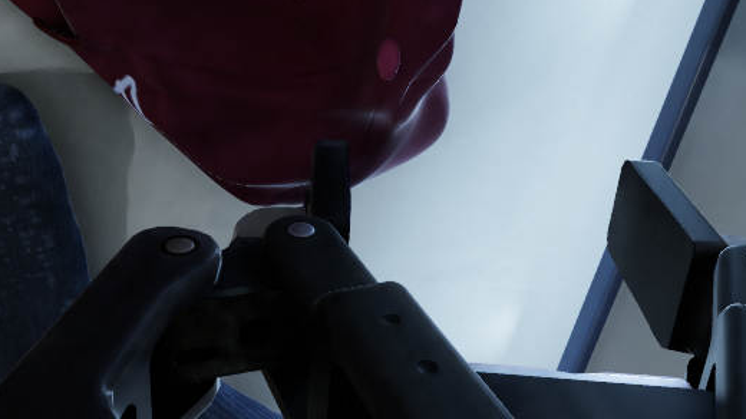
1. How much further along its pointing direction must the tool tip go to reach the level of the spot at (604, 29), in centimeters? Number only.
25
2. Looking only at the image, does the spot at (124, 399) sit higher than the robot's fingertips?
no
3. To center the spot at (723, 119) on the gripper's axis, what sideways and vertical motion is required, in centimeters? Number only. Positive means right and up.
[14, -5]
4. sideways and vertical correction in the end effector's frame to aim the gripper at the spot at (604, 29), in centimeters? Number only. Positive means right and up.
[10, -3]
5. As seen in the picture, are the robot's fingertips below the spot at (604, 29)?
yes
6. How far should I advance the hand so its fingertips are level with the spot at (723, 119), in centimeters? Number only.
18
